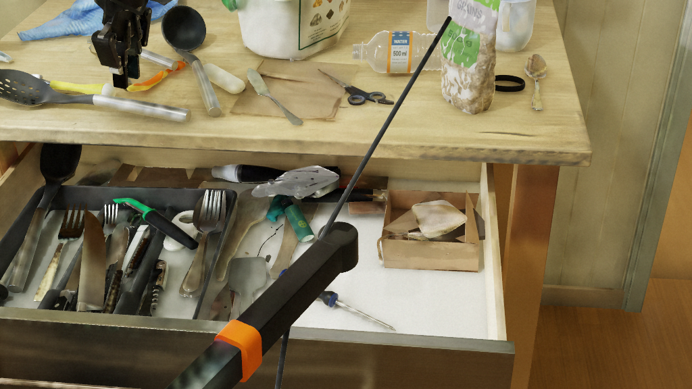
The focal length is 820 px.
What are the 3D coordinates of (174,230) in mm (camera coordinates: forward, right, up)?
(1297, -272, -57)

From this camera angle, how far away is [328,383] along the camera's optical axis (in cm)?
94.8

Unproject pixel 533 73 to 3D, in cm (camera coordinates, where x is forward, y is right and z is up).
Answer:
(137.0, 31.4, 20.2)

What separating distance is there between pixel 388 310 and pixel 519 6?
58.1 centimetres

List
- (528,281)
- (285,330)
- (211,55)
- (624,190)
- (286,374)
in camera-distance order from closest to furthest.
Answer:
(285,330), (286,374), (528,281), (211,55), (624,190)

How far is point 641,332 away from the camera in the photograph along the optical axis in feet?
6.99

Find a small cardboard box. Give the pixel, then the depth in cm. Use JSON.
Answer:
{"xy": [448, 238], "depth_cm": 126.2}

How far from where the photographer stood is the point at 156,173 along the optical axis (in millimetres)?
1440

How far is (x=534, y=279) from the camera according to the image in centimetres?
132.7

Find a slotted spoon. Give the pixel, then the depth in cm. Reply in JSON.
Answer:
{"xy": [28, 81], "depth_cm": 132.8}

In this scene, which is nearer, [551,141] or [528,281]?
[551,141]

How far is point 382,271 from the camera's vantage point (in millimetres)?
1249

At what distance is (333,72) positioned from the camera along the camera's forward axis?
139.2cm

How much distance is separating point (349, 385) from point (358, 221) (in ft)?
1.48

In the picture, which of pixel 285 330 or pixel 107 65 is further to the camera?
pixel 107 65

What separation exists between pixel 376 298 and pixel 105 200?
50.5cm

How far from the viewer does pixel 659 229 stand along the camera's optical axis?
6.697 ft

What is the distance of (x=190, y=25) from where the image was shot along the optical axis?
4.933 ft

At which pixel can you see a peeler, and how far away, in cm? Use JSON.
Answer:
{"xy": [159, 217], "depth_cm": 131.8}

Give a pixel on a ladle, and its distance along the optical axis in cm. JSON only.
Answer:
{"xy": [188, 28], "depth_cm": 150.4}

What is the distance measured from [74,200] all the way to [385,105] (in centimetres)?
55.0

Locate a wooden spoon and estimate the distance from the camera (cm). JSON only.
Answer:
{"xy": [259, 206], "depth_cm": 138.5}
